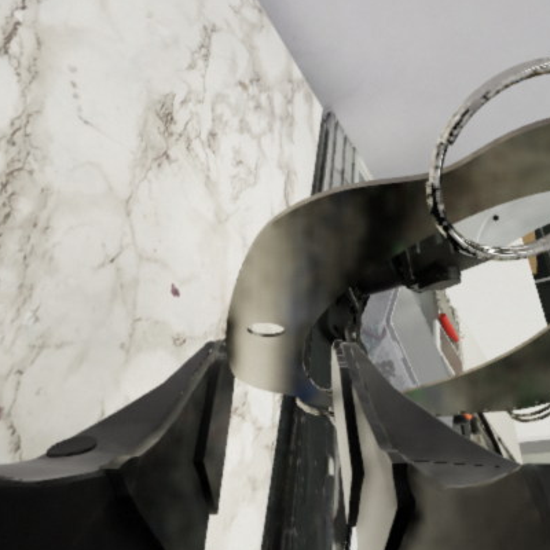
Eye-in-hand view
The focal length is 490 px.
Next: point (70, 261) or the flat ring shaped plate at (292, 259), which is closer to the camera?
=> flat ring shaped plate at (292, 259)
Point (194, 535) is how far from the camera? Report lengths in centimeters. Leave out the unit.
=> 10.9
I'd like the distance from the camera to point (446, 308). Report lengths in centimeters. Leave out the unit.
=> 100.4
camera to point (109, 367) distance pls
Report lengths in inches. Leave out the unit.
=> 10.6
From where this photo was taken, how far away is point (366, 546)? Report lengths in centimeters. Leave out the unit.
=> 10.2
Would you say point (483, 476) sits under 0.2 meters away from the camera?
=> Yes.
